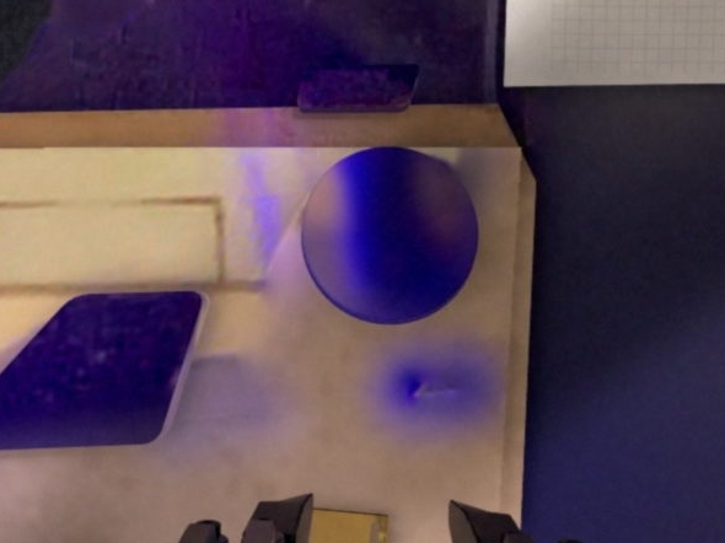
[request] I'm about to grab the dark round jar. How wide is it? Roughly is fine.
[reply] The physical width of the dark round jar comes out to 6 centimeters.
